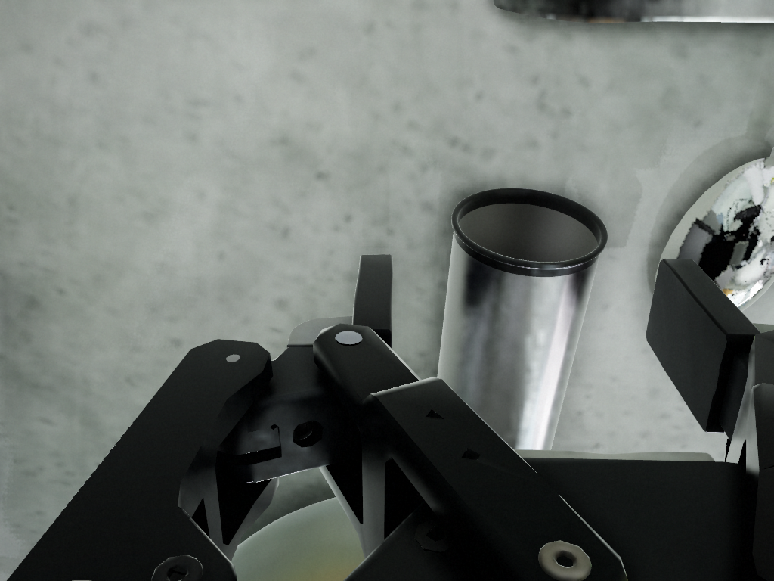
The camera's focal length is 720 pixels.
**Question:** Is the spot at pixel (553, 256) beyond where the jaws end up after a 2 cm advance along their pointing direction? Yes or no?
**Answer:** no

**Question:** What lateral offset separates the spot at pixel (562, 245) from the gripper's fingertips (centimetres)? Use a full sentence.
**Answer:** Taken left-right from the claw, the spot at pixel (562, 245) is located 1.1 cm to the right.

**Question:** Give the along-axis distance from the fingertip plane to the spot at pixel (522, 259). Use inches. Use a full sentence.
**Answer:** Along the tool axis, the spot at pixel (522, 259) sits beyond the tool tip by 0.4 in.

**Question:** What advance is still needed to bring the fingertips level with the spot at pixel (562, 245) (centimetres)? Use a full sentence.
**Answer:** Looking down the gripper's axis, the fingertips are behind the spot at pixel (562, 245) by 0.5 cm.

